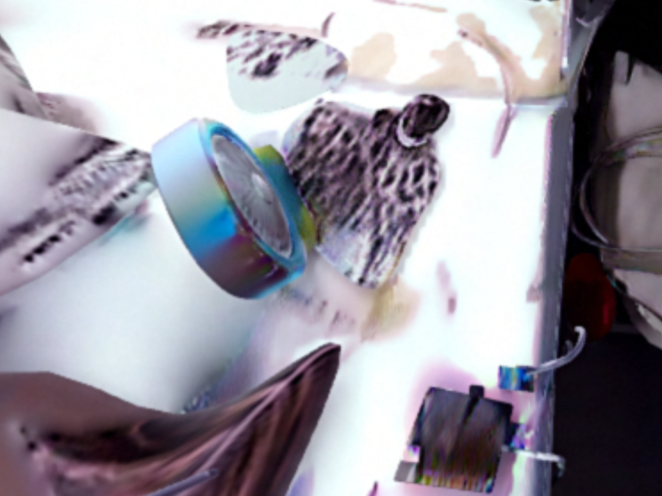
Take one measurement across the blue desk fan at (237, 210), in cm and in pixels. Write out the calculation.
Physical span ~ 26.1 cm
Edge pixels: (191, 117), (277, 290)
Apparent span = sqrt((277 - 191)**2 + (290 - 117)**2) = 193 px
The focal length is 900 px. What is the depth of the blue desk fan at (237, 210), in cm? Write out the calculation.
Depth = focal length * physical span / apparent span = 900 * 26.1 / 193 = 121.7 cm
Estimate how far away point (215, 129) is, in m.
1.247
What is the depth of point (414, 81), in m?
1.358
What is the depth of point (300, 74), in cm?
140.3
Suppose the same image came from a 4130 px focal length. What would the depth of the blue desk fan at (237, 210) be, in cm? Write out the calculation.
Depth = focal length * physical span / apparent span = 4130 * 26.1 / 193 = 558.5 cm
